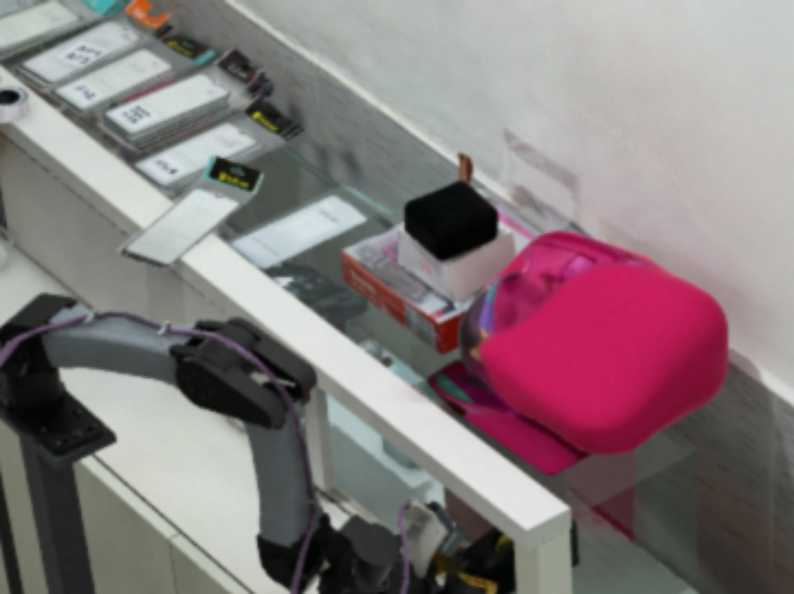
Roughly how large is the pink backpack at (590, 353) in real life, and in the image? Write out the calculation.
True size ≈ 27.6 cm
Edge pixels: (521, 458), (653, 260)
Apparent size = √((653 − 521)² + (458 − 260)²) = 238 px
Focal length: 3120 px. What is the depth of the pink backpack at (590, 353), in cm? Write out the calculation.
Distance = focal length × true size ÷ apparent size = 3120 × 27.6 ÷ 238 = 361.8 cm
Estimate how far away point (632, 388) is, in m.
3.51
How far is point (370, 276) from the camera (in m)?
3.75
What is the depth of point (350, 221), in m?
3.92
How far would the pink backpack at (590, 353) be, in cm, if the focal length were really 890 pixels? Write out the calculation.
Distance = focal length × true size ÷ apparent size = 890 × 27.6 ÷ 238 = 103.2 cm
